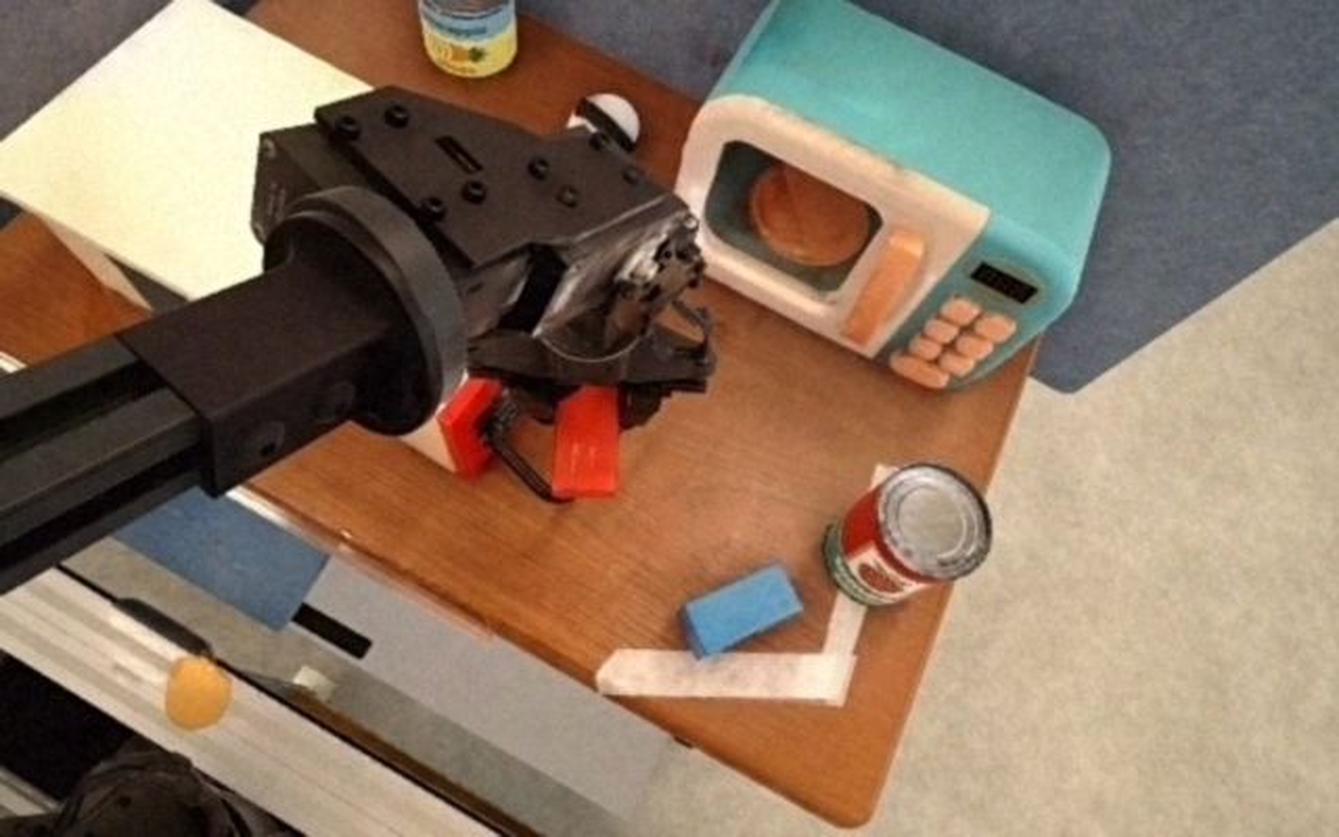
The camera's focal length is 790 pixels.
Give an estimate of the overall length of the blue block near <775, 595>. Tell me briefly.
Around 6.3 centimeters long.

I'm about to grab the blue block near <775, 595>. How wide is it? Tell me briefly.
Approximately 2.9 centimeters.

